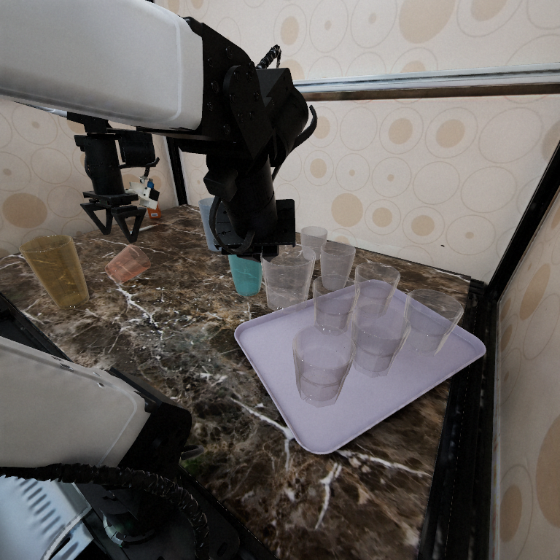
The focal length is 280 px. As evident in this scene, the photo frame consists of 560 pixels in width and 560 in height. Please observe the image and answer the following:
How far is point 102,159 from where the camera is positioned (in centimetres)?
54.9

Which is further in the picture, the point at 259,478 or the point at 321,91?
the point at 321,91

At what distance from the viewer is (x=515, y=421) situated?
377 mm

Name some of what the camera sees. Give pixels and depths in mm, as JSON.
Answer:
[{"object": "clear glass", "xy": [291, 270], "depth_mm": 387}, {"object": "yellow glass", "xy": [57, 280], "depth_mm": 540}]

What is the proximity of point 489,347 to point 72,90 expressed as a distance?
717 millimetres

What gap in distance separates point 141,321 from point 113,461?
0.400m

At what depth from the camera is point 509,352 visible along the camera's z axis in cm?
50.1

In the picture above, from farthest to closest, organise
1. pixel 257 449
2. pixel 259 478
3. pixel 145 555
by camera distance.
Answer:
pixel 257 449 → pixel 259 478 → pixel 145 555

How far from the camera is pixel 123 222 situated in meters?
0.579

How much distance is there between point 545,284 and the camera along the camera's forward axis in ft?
1.493

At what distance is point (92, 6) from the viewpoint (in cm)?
11.9

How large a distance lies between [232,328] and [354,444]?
28.6 centimetres

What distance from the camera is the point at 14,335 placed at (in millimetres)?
515

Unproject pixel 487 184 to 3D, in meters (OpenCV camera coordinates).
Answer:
(0.480, -0.220, 0.644)

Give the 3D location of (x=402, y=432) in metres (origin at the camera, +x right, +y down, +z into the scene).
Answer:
(0.161, 0.201, 0.367)

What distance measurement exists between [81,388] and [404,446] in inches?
14.29

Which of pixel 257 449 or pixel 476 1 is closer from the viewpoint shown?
pixel 257 449

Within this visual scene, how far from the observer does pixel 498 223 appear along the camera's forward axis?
663 millimetres
